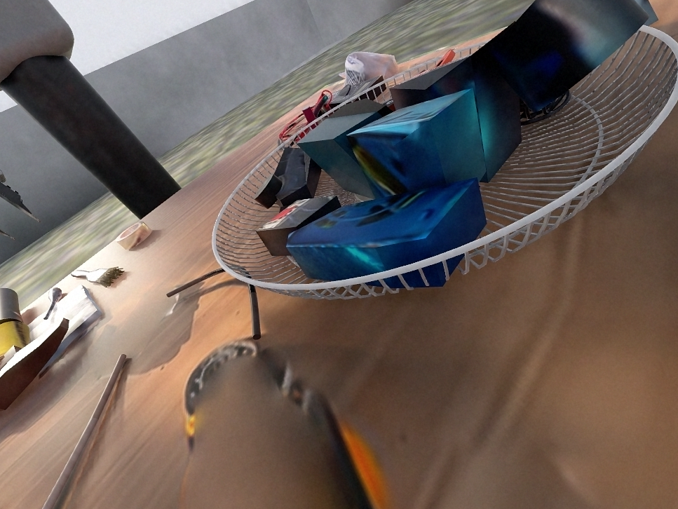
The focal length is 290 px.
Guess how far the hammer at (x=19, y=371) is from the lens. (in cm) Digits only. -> 28.3
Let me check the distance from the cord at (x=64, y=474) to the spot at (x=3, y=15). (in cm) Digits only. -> 74.3
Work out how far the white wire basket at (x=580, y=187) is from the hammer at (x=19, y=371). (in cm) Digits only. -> 45.0
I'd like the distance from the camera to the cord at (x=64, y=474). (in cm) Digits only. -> 18.4
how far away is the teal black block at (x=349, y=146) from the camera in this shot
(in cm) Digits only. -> 21.0
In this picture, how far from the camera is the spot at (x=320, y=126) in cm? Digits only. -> 26.9
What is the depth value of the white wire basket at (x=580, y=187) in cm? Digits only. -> 11.7
